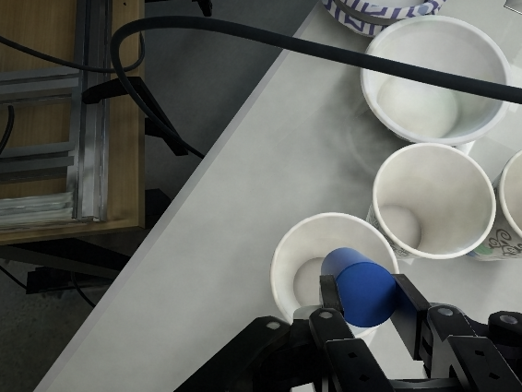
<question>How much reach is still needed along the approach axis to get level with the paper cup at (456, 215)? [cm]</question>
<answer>13.4</answer>
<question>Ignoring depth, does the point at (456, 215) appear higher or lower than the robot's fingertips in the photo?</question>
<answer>higher</answer>
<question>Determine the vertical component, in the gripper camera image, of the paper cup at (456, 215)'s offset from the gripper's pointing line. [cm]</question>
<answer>up: 1.0</answer>
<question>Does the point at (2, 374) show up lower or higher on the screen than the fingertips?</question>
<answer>lower</answer>
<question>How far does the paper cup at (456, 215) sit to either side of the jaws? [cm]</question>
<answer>right: 10.6</answer>
